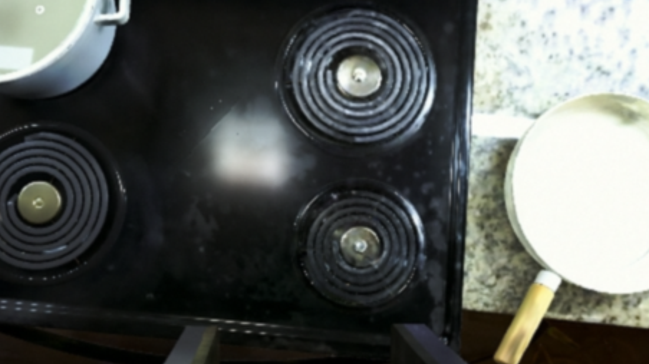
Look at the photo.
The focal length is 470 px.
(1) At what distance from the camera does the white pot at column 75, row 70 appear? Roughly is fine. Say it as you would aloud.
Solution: Fifty-six centimetres.
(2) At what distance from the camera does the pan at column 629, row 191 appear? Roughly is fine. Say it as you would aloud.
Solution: Seventy-six centimetres.
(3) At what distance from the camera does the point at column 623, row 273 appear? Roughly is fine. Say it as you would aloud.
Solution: Seventy-four centimetres.
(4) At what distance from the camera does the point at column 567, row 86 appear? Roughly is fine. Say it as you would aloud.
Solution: Seventy-eight centimetres.
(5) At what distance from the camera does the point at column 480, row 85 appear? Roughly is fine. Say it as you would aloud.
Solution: Seventy-six centimetres.
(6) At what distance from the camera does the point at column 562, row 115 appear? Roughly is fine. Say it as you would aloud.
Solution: Seventy-six centimetres.
